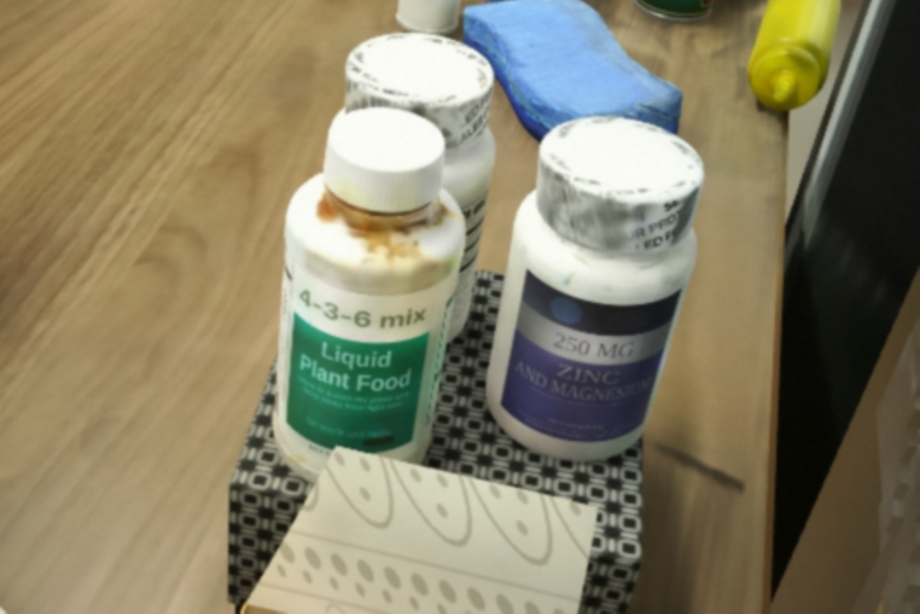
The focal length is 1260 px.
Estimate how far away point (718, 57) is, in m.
0.666
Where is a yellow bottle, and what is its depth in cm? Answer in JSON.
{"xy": [811, 2], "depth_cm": 63.9}
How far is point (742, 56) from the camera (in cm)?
67.0
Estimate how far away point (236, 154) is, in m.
0.557
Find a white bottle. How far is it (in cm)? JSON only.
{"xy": [595, 308], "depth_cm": 30.7}
